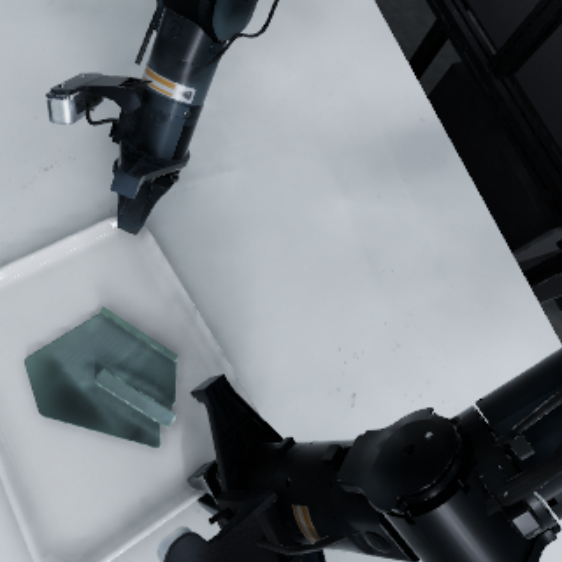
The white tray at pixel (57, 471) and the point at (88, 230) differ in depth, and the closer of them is the white tray at pixel (57, 471).
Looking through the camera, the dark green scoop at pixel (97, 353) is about 45.7 centimeters away.
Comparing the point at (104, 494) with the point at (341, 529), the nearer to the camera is the point at (341, 529).
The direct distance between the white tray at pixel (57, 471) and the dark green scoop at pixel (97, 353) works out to 9.5 centimeters.
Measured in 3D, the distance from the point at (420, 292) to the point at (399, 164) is 16.1 centimeters.
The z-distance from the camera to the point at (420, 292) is 56.8 centimeters.
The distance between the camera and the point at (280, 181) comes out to 57.2 centimeters.
